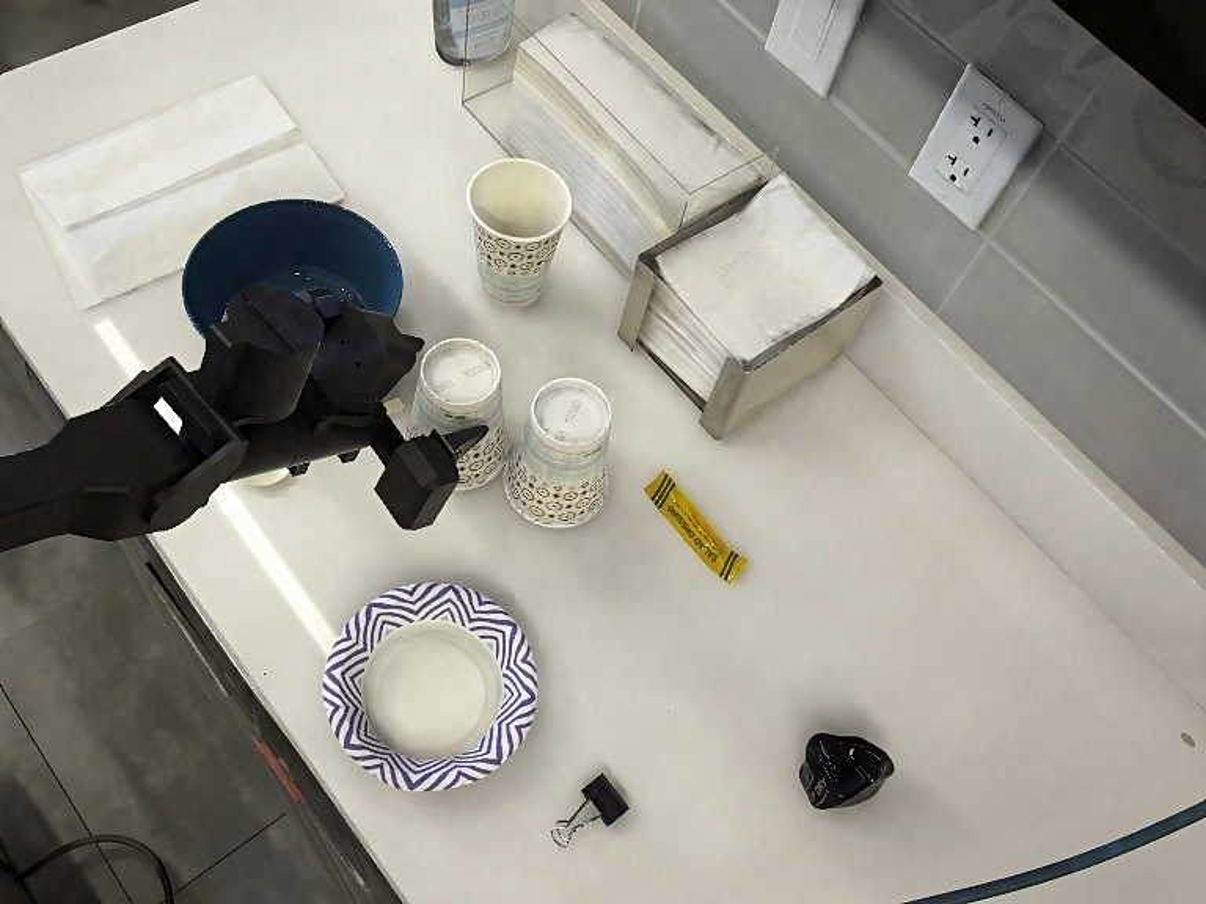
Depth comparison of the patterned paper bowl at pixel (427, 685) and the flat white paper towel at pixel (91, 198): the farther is the flat white paper towel.
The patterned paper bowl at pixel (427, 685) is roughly 148 mm across.
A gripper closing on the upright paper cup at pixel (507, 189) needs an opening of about 79 mm.
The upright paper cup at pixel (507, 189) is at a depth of 977 mm.
